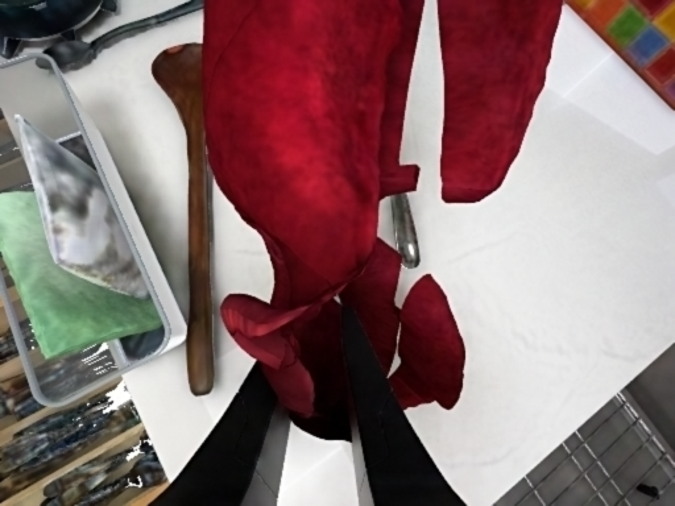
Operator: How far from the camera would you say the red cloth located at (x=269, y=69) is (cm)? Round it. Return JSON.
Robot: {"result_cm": 7}
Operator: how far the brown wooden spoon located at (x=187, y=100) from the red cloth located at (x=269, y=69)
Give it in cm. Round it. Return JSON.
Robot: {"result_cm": 26}
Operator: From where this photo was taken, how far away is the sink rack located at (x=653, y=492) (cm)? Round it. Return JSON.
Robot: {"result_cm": 43}
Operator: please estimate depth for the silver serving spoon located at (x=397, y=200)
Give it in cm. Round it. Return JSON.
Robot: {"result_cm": 27}
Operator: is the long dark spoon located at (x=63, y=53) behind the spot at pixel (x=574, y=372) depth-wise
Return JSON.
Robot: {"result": true}
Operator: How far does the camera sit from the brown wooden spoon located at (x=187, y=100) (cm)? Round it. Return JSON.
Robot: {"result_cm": 28}
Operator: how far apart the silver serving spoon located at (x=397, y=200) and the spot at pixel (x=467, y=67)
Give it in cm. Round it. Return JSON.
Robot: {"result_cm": 18}
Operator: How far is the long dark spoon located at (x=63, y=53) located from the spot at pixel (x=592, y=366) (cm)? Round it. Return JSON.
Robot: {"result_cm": 54}
